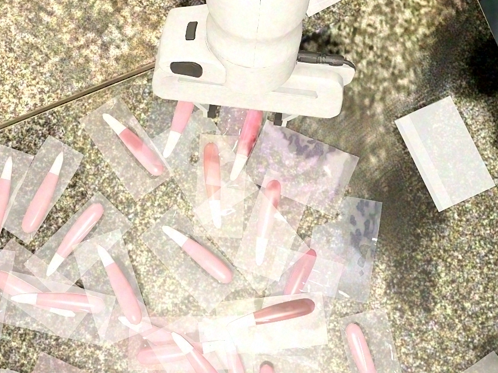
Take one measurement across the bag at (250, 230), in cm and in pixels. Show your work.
True size ≈ 11.6 cm
Opposite edges: (217, 192), (284, 271)
Size in the image = sqrt((284 - 217)^2 + (271 - 192)^2) = 104 px
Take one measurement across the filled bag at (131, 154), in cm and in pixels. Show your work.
True size ≈ 11.7 cm
Opposite edges: (98, 107), (155, 187)
Size in the image = sqrt((155 - 98)^2 + (187 - 107)^2) = 98 px
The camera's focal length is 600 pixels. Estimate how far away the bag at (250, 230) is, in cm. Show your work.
Depth = focal length * true size / size in the image = 600 * 11.6 / 104 = 66.9 cm
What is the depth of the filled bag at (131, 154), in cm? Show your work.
Depth = focal length * true size / size in the image = 600 * 11.7 / 98 = 71.6 cm
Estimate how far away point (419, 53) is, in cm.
73.9
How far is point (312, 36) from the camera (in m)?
0.740
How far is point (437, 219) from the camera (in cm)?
71.2
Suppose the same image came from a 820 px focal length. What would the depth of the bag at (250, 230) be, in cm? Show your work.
Depth = focal length * true size / size in the image = 820 * 11.6 / 104 = 91.5 cm
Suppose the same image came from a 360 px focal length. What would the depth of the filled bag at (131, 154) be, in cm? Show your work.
Depth = focal length * true size / size in the image = 360 * 11.7 / 98 = 43.0 cm
